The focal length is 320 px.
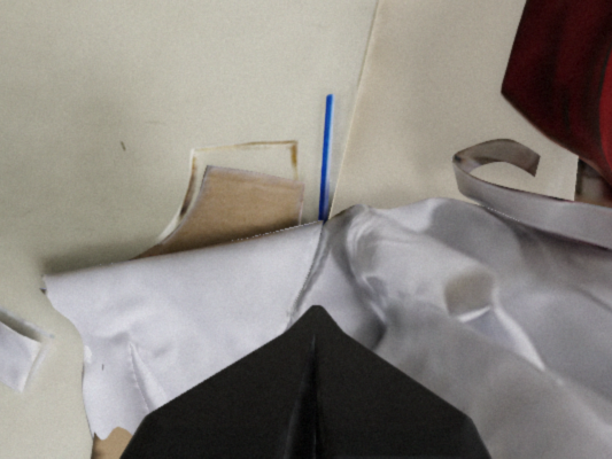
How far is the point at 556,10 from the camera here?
7.64 inches

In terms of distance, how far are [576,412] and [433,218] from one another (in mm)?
97

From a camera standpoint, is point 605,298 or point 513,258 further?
point 513,258

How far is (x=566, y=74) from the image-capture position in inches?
7.15

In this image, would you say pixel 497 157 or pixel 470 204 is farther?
pixel 497 157

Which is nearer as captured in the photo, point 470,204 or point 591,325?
point 591,325

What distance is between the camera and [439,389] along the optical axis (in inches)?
5.27

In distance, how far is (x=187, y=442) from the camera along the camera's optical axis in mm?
37

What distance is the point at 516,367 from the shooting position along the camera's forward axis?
11.7cm

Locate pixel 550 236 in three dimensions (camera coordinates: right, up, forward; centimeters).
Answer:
(11.4, -0.3, 14.2)

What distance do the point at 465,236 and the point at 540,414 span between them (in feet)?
0.260

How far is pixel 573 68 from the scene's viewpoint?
17.8 centimetres

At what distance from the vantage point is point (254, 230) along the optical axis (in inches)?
8.46

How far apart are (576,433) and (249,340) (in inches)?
5.96

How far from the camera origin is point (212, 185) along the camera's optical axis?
8.83 inches

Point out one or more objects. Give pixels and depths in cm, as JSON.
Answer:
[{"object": "blue stick", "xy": [326, 188], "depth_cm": 21.3}, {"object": "narrow white fabric strip", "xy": [17, 356], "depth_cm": 21.3}]

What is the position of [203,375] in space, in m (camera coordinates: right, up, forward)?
(-0.060, -0.086, 0.190)

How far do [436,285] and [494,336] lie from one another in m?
0.031
